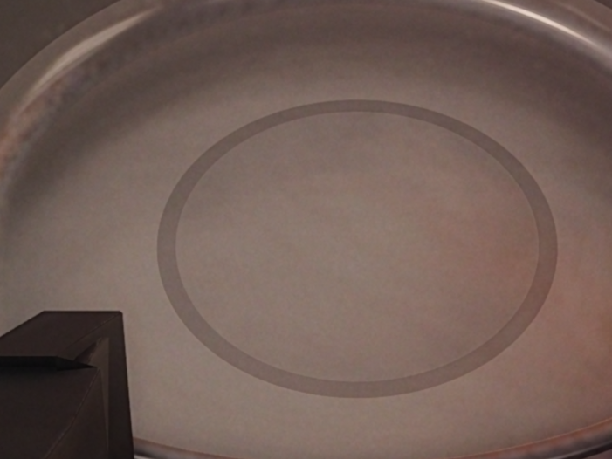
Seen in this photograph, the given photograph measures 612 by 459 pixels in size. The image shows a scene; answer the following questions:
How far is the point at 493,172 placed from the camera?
14.7 cm

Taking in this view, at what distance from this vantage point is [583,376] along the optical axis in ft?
0.416

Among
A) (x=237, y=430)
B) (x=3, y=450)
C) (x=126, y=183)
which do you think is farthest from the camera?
(x=126, y=183)

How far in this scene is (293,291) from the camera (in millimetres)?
136

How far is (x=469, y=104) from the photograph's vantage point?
154mm

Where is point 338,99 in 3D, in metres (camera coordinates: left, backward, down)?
(-0.004, -0.155, -0.016)

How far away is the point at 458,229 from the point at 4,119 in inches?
2.10

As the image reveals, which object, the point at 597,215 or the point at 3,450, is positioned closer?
the point at 3,450

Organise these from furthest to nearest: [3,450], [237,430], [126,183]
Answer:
[126,183] → [237,430] → [3,450]

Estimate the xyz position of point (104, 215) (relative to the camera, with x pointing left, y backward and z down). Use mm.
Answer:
(22, -143, -1)

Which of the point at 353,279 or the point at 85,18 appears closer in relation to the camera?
the point at 353,279

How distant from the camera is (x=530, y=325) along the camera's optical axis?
13.1 centimetres

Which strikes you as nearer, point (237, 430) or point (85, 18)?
point (237, 430)

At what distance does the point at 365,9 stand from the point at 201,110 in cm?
2.7

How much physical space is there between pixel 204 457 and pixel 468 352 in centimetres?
4.8

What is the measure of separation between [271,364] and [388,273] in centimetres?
1.7

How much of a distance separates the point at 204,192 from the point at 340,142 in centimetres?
1.7

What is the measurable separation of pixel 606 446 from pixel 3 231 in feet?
0.253

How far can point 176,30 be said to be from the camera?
0.536ft

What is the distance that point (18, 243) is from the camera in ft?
0.461

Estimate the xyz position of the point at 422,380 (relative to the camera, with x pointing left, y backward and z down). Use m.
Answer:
(-0.011, -0.127, 0.015)

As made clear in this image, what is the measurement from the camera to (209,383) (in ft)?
0.419

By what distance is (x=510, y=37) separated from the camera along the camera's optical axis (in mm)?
161
